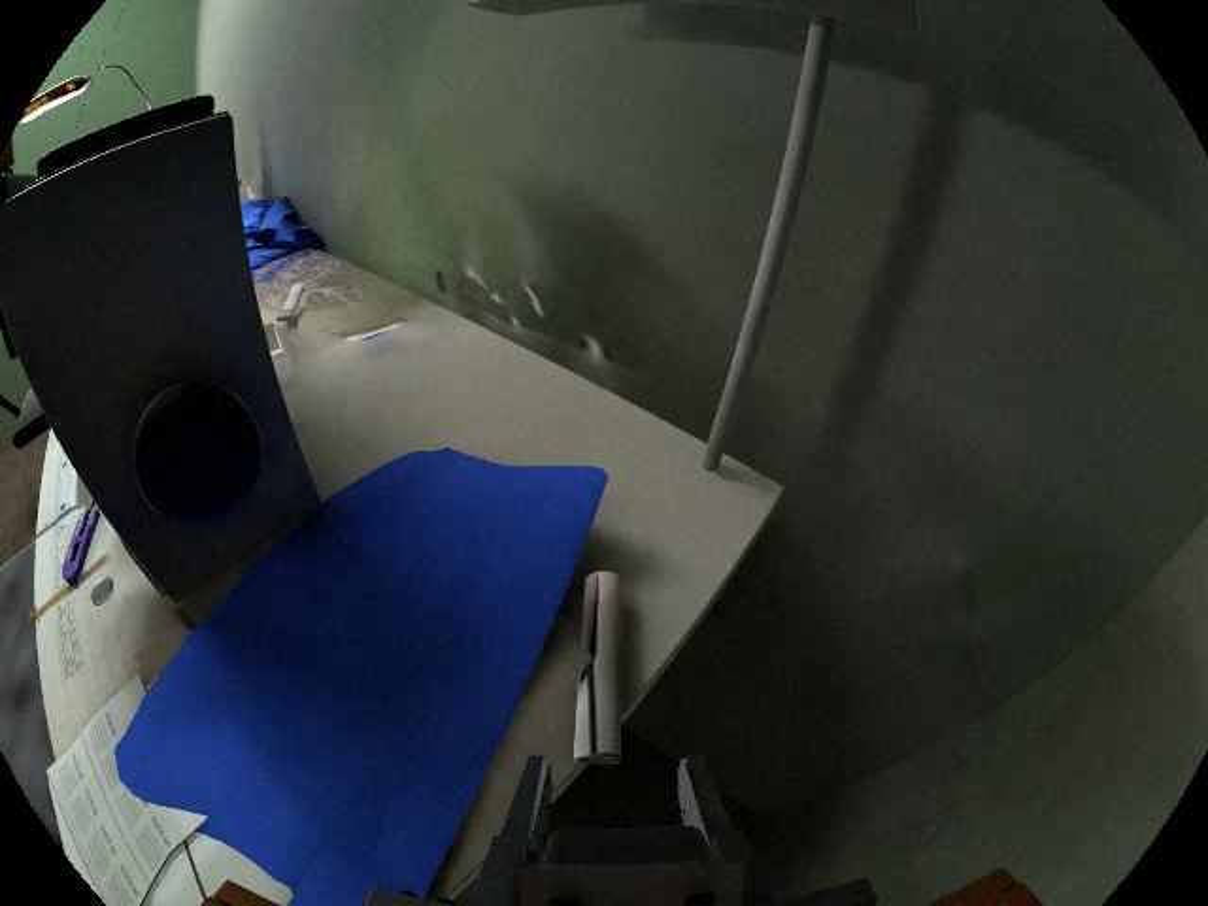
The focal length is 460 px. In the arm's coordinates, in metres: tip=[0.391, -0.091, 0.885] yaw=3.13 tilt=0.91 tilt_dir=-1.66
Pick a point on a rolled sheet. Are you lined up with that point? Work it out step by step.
Rolled sheet: at (597, 631)
Where the gripper would land if lowered straight down: (556, 842)
Error right in the picture: about -0.001 m
Error up in the picture: about 0.082 m
Picture right, in the arm's axes = (cos(yaw), sin(yaw)) = (cos(3.13), sin(3.13)) = (-1.000, 0.012)
Picture up, in the arm's axes = (-sin(yaw), cos(yaw)) = (-0.012, -1.000)
Move = error right * picture right + error up * picture up = -0.001 * (-1.000, 0.012) + 0.082 * (-0.012, -1.000) = (0.000, -0.082) m
Target = tip + move = (0.391, -0.091) + (0.000, -0.082) = (0.391, -0.173) m
Length of the move = sqrt(0.000^2 + (-0.082)^2) = 0.082 m
Lined up (within 0.02 m)? 0.082 >= 0.02, so no
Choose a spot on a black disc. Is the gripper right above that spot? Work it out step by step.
Black disc: at (210, 452)
Where the gripper would land if lowered straight down: (556, 842)
Error right in the picture: about -0.192 m
Error up in the picture: about 0.097 m
Picture right, in the arm's axes = (cos(yaw), sin(yaw)) = (cos(3.13), sin(3.13)) = (-1.000, 0.012)
Picture up, in the arm's axes = (-sin(yaw), cos(yaw)) = (-0.012, -1.000)
Move = error right * picture right + error up * picture up = -0.192 * (-1.000, 0.012) + 0.097 * (-0.012, -1.000) = (0.191, -0.099) m
Target = tip + move = (0.391, -0.091) + (0.191, -0.099) = (0.582, -0.190) m
Length of the move = sqrt(0.191^2 + (-0.099)^2) = 0.215 m
Lined up (within 0.02 m)? 0.215 >= 0.02, so no
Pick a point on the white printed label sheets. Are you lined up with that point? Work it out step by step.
White printed label sheets: at (138, 693)
Where the gripper would land if lowered straight down: (556, 842)
Error right in the picture: about -0.260 m
Error up in the picture: about -0.009 m (as if seen from straight overhead; perspective puts the point's pixel above the landing spot)
Picture right, in the arm's axes = (cos(yaw), sin(yaw)) = (cos(3.13), sin(3.13)) = (-1.000, 0.012)
Picture up, in the arm's axes = (-sin(yaw), cos(yaw)) = (-0.012, -1.000)
Move = error right * picture right + error up * picture up = -0.260 * (-1.000, 0.012) + (-0.009) * (-0.012, -1.000) = (0.260, 0.006) m
Target = tip + move = (0.391, -0.091) + (0.260, 0.006) = (0.651, -0.085) m
Length of the move = sqrt(0.260^2 + 0.006^2) = 0.260 m
Lined up (within 0.02 m)? 0.260 >= 0.02, so no
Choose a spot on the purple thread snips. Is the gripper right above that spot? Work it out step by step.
Purple thread snips: at (87, 533)
Where the gripper would land if lowered straight down: (556, 842)
Error right in the picture: about -0.411 m
Error up in the picture: about 0.082 m
Picture right, in the arm's axes = (cos(yaw), sin(yaw)) = (cos(3.13), sin(3.13)) = (-1.000, 0.012)
Picture up, in the arm's axes = (-sin(yaw), cos(yaw)) = (-0.012, -1.000)
Move = error right * picture right + error up * picture up = -0.411 * (-1.000, 0.012) + 0.082 * (-0.012, -1.000) = (0.410, -0.087) m
Target = tip + move = (0.391, -0.091) + (0.410, -0.087) = (0.801, -0.178) m
Length of the move = sqrt(0.410^2 + (-0.087)^2) = 0.419 m
Lined up (within 0.02 m)? 0.419 >= 0.02, so no
